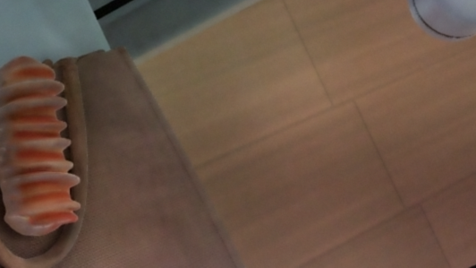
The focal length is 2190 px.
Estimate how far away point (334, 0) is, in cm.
366.7
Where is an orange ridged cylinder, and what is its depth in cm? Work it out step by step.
Location: (42, 190)
Opposite edges: (17, 56), (46, 233)
Size in pixels = √((46 - 17)² + (233 - 56)²) = 179 px
Actual size ≈ 14.6 cm
Distance from the camera = focal length × actual size / size in pixels = 2190 × 14.6 / 179 = 178.6 cm
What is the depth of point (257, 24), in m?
3.48
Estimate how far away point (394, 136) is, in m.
3.63
